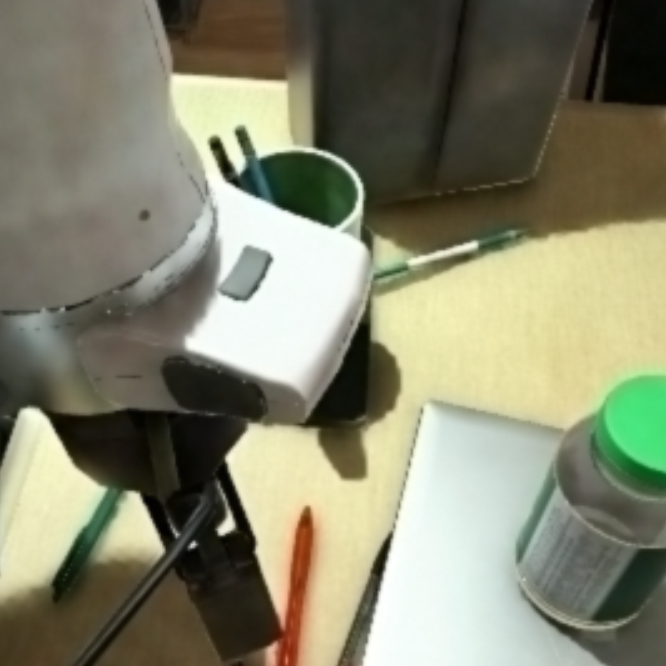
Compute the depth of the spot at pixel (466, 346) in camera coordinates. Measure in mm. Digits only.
742
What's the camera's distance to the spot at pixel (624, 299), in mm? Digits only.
779
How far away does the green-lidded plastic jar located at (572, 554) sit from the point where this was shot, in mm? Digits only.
524
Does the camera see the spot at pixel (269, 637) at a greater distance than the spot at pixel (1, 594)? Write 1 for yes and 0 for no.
0
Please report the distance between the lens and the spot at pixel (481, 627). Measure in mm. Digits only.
580
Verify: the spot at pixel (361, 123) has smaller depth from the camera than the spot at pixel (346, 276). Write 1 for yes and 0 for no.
0
